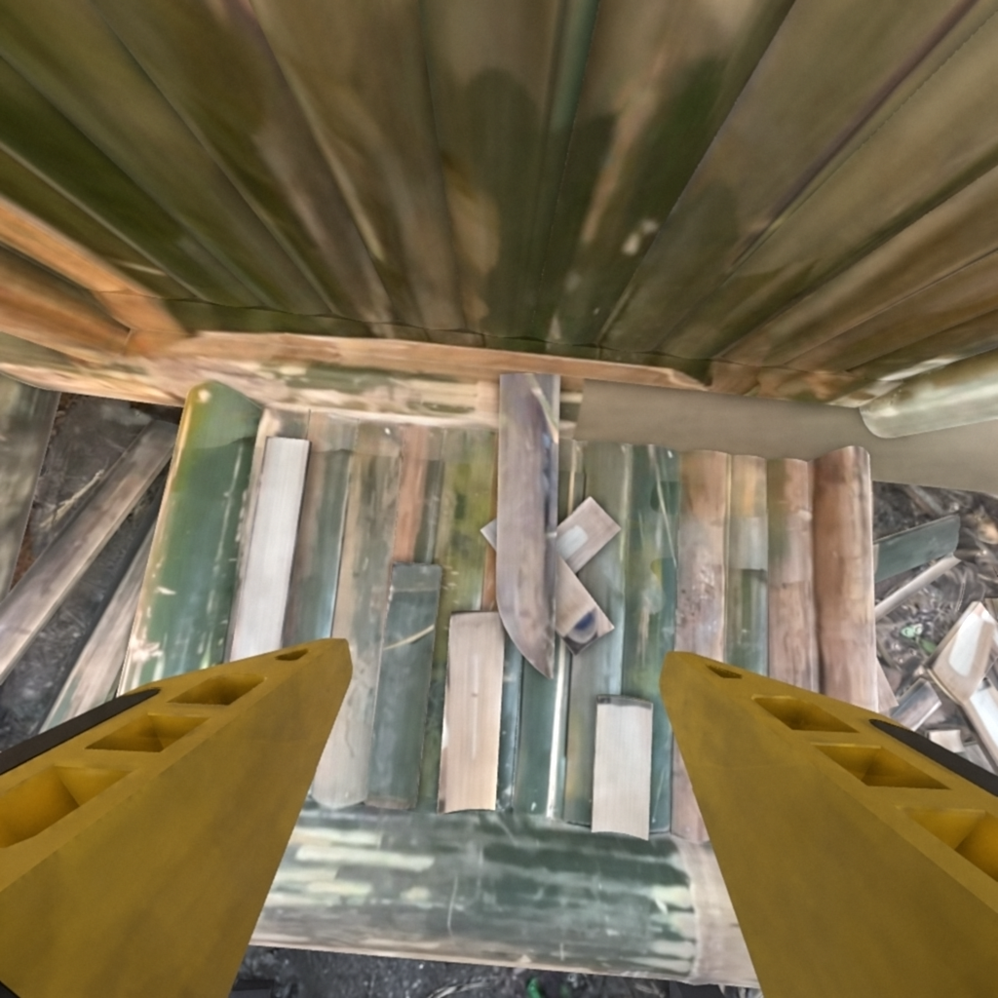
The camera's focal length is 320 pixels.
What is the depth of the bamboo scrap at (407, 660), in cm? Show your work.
True span ≈ 21.8 cm
Endpoints: (389, 808), (419, 563)
Span in pixels = √((419 - 389)² + (808 - 563)²) = 247 px
Distance = focal length × true span / span in pixels = 320 × 21.8 / 247 = 28.2 cm
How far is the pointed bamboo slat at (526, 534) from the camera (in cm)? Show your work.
True span ≈ 26.0 cm
Endpoints: (524, 656), (530, 373)
Span in pixels = √((530 - 524)² + (656 - 373)²) = 283 px
Distance = focal length × true span / span in pixels = 320 × 26.0 / 283 = 29.4 cm
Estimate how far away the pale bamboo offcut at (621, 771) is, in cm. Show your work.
True span ≈ 12.1 cm
Endpoints: (619, 832), (624, 695)
Span in pixels = √((624 - 619)² + (832 - 695)²) = 137 px
Distance = focal length × true span / span in pixels = 320 × 12.1 / 137 = 28.3 cm
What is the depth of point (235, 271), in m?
0.226
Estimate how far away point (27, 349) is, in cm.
30.5
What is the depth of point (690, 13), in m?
0.093
